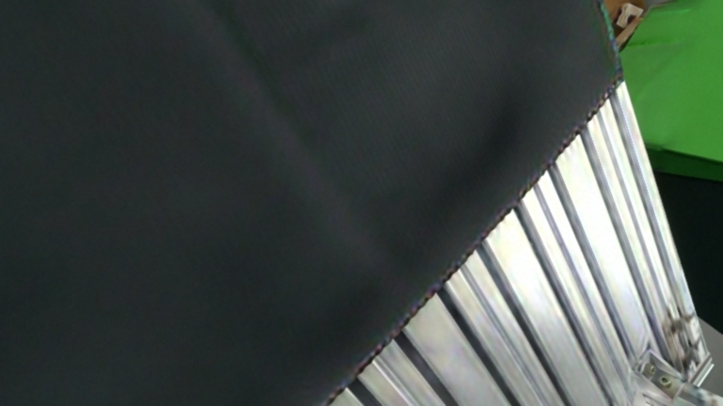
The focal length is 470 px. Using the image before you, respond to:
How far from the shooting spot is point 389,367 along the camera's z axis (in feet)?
0.963

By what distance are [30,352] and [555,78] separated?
331 millimetres

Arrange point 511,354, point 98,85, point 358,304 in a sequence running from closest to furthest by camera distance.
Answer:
point 98,85
point 358,304
point 511,354

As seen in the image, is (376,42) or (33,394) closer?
(33,394)

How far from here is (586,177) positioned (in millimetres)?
353

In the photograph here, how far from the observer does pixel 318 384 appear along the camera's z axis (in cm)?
26.8

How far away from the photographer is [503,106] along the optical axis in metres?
0.298

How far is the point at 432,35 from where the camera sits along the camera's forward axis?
262mm

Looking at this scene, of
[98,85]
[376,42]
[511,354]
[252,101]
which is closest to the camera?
[98,85]

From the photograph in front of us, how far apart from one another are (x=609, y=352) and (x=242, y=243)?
0.358 metres

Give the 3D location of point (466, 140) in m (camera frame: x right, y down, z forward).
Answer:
(0.065, -0.039, 0.289)

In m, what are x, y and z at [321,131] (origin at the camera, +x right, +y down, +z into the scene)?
(-0.021, -0.037, 0.240)

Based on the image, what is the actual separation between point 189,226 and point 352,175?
88 millimetres

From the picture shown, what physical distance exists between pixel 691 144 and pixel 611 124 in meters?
0.686

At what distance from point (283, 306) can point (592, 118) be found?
26.1 cm

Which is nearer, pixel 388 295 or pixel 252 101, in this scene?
pixel 252 101

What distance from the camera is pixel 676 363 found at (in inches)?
18.97

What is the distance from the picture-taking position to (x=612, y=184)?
37.1cm

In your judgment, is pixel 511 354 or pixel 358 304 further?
pixel 511 354

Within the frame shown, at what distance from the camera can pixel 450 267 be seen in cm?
30.1

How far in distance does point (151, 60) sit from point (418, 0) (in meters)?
0.141

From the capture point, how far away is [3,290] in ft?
0.610

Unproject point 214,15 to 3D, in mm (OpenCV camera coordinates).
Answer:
(-65, -83, 205)
